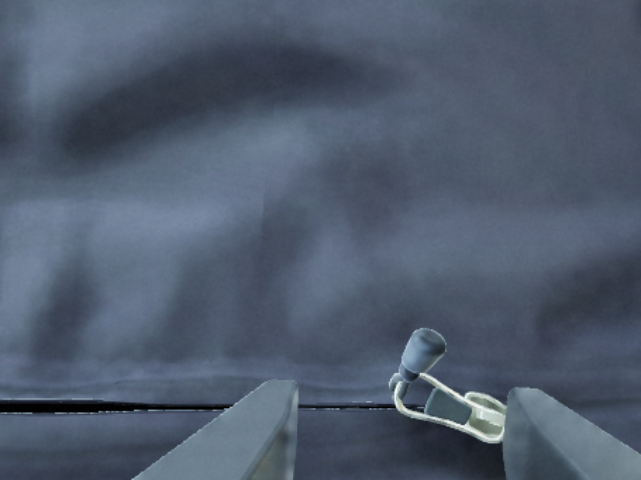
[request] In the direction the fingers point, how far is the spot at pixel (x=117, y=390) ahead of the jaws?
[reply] 3.3 centimeters
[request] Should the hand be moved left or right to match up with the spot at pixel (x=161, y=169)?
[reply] left
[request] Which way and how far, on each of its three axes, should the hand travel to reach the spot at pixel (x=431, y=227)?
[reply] right 0.9 centimeters, then up 1.1 centimeters, then forward 5.7 centimeters
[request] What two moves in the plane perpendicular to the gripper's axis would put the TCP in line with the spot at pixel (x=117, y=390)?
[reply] left 5.1 centimeters, then down 1.2 centimeters
